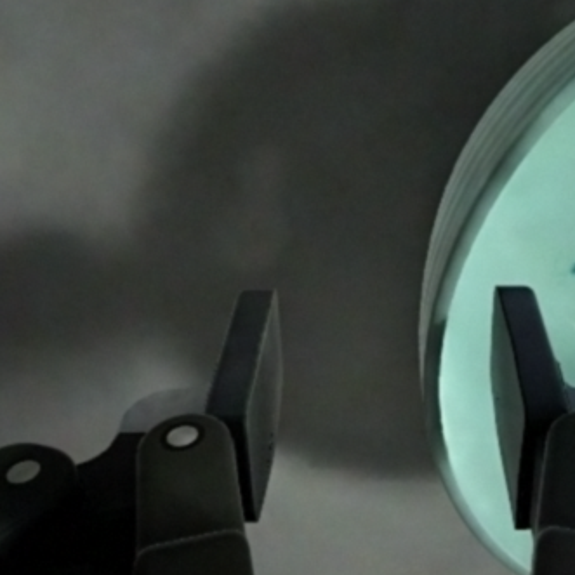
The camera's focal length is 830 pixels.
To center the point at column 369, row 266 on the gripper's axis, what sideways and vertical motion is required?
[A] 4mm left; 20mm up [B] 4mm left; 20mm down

[B]

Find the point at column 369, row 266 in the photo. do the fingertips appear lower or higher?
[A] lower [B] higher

[A]

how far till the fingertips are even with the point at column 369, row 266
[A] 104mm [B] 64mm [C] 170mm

[B]

